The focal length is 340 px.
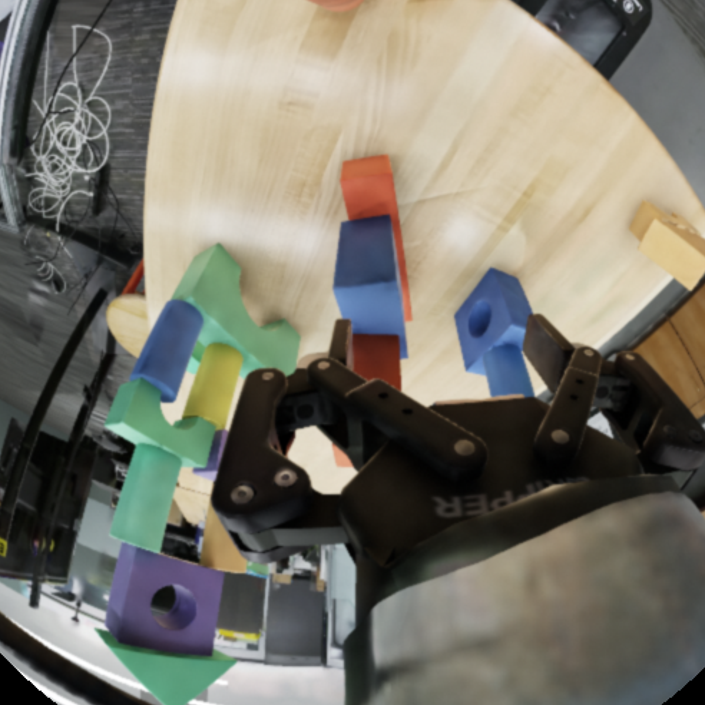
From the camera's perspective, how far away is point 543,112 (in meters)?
0.184

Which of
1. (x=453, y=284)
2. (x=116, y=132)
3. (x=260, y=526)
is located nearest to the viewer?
(x=260, y=526)

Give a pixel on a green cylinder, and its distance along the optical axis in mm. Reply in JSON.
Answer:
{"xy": [152, 515], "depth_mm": 187}

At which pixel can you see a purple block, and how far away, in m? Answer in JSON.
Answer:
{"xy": [189, 619], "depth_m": 0.181}

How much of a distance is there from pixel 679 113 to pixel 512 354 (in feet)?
5.406

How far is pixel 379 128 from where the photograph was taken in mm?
210

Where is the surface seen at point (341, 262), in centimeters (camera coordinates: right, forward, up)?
(-0.7, 20.4, 5.5)

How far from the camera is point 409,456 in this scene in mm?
82

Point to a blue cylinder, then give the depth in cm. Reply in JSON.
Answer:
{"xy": [174, 358], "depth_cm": 22.6}

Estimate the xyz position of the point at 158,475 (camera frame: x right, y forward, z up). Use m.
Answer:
(-0.134, 0.202, -0.088)

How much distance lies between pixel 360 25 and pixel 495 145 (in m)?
0.136

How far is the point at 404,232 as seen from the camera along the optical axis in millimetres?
284

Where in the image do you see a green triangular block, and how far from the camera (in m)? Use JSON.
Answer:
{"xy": [214, 665], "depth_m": 0.166}

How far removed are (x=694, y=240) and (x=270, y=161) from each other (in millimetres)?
396

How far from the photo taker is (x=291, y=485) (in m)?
0.072

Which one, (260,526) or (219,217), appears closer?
(260,526)

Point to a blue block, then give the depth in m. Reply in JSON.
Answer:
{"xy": [360, 288], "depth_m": 0.189}

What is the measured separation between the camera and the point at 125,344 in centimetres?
95.2

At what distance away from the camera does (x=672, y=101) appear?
0.667 meters

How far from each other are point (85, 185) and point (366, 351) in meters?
1.723

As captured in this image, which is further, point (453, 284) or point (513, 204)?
point (453, 284)

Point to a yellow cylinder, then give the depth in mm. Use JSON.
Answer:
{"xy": [215, 368], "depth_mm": 277}

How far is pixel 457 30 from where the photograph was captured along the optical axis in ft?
0.477
